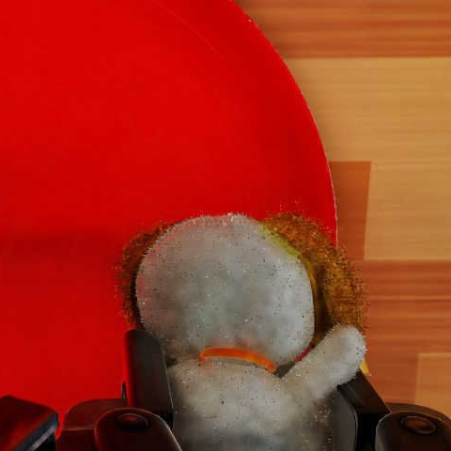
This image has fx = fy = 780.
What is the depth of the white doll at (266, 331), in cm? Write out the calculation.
Physical size ≈ 4.0 cm
Edges: (152, 335), (362, 328)
Size in pixels = sqrt((362 - 152)^2 + (335 - 328)^2) = 210 px
Depth = focal length * physical size / size in pixels = 780 * 4.0 / 210 = 14.9 cm
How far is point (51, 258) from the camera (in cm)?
22.5
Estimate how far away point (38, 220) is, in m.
0.22
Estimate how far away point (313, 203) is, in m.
0.21
